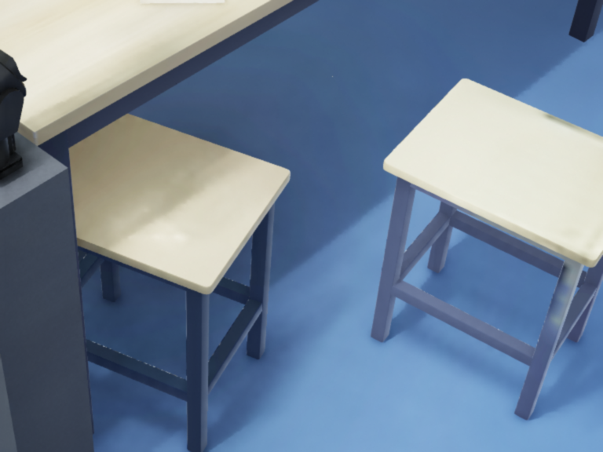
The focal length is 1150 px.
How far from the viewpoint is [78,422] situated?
5.884 ft

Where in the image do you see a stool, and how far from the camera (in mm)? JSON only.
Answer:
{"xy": [128, 211], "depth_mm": 1787}

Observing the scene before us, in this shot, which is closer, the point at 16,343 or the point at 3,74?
the point at 3,74

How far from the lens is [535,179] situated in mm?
1910

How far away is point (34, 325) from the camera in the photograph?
1.569 m

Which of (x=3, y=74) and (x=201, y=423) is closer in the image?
(x=3, y=74)

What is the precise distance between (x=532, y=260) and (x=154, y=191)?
30.97 inches

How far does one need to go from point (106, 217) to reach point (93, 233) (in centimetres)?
3.9

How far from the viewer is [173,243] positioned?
5.721 feet

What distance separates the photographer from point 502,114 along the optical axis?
202.8cm

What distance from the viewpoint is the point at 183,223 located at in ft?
5.827

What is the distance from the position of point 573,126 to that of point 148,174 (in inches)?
29.44

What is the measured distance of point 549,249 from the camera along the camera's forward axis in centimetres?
184.5

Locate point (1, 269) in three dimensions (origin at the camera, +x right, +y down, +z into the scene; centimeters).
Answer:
(-37.9, 5.5, 145.0)

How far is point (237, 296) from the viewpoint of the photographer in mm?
2084

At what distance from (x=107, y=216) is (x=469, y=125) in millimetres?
652

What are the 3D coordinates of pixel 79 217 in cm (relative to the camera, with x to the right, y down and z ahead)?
(-34.2, -1.3, 177.0)

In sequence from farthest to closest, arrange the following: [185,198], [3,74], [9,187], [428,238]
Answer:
[428,238]
[185,198]
[9,187]
[3,74]
